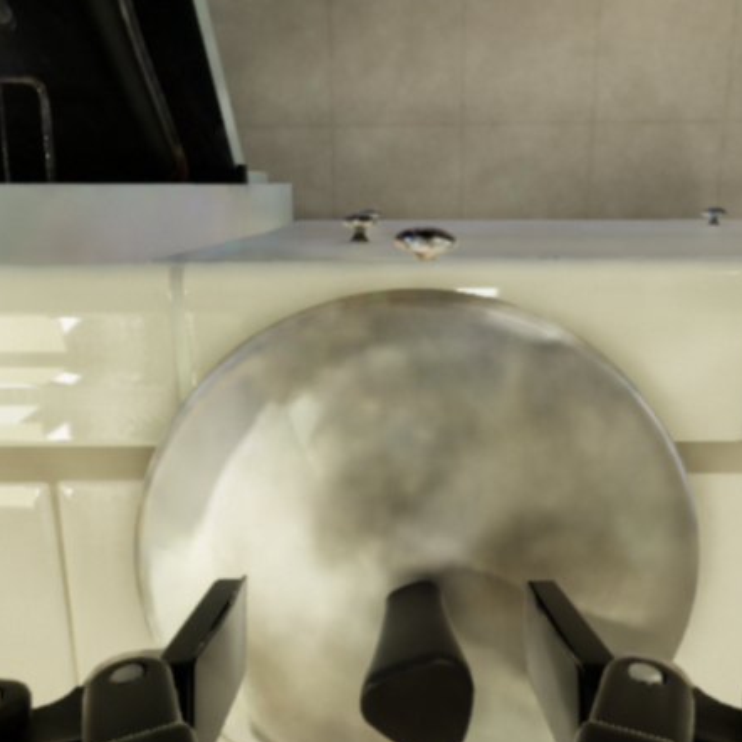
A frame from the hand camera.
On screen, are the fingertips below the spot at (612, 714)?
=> no
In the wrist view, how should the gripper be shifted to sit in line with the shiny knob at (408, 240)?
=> right: 11 millimetres, then up: 112 millimetres
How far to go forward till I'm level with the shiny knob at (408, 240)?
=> around 131 millimetres
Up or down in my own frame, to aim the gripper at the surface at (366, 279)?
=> up
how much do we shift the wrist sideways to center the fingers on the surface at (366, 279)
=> left: 5 millimetres
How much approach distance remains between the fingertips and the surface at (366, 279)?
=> around 11 millimetres
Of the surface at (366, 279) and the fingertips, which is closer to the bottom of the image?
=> the fingertips
